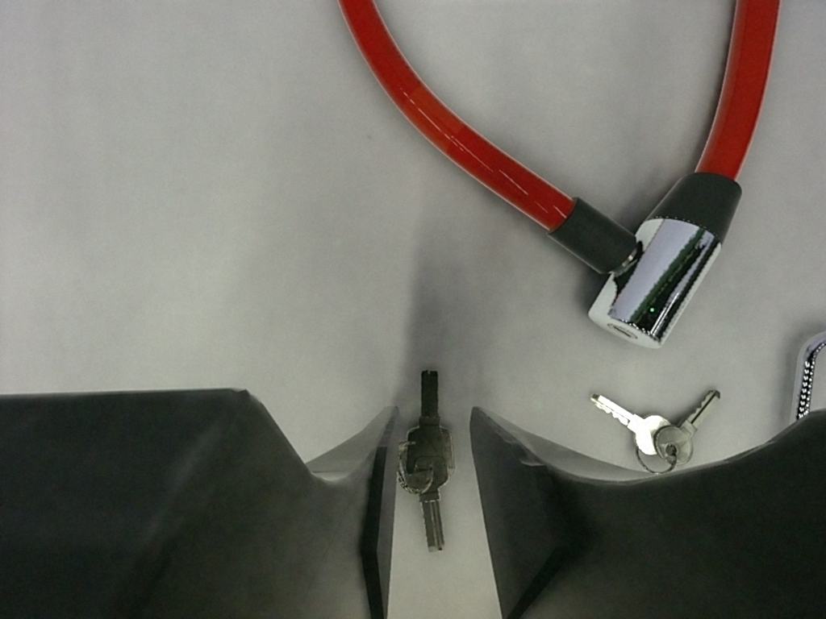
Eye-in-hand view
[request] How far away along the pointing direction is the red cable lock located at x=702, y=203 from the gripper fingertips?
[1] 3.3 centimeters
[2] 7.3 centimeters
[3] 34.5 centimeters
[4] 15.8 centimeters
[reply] [1]
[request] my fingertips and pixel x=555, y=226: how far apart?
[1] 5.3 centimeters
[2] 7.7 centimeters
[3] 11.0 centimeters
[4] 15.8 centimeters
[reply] [2]
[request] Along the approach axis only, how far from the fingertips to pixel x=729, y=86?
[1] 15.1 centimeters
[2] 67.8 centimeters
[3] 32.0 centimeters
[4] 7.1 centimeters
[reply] [4]
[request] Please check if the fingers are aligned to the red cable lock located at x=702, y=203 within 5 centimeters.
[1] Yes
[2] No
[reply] [2]
